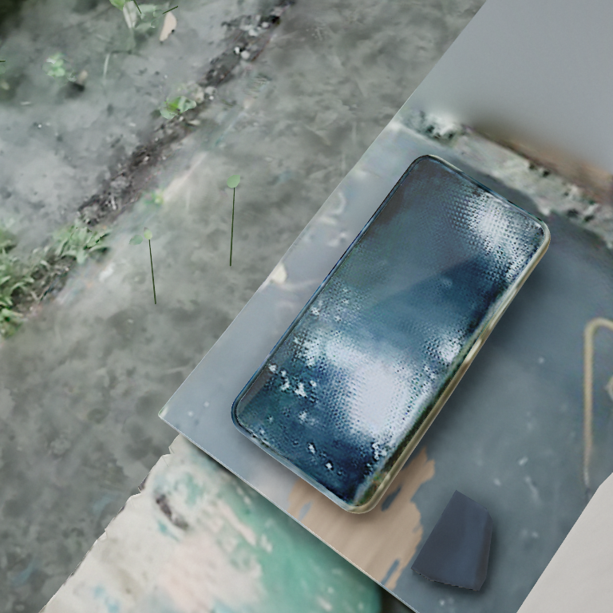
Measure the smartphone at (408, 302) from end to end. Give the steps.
Actual size ≈ 16.0 cm
Opposite edges: (292, 471), (488, 188)
Size in pixels = √((488 - 292)² + (471 - 188)²) = 344 px
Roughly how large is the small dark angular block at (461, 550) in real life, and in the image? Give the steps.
Actual size ≈ 3.6 cm
Opposite edges: (442, 583), (486, 507)
Size in pixels = √((486 - 442)² + (583 - 507)²) = 88 px
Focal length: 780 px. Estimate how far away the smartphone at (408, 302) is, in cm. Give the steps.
Depth = focal length · actual size / size in pixels = 780 · 16.0 / 344 = 36.3 cm
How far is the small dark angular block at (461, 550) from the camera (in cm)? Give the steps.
Depth = focal length · actual size / size in pixels = 780 · 3.6 / 88 = 31.9 cm
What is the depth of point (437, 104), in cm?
41.6
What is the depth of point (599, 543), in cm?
7.5
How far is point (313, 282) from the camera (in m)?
0.386
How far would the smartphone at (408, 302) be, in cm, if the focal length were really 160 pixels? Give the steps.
Depth = focal length · actual size / size in pixels = 160 · 16.0 / 344 = 7.4 cm
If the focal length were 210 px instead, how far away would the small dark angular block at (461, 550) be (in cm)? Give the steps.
Depth = focal length · actual size / size in pixels = 210 · 3.6 / 88 = 8.6 cm
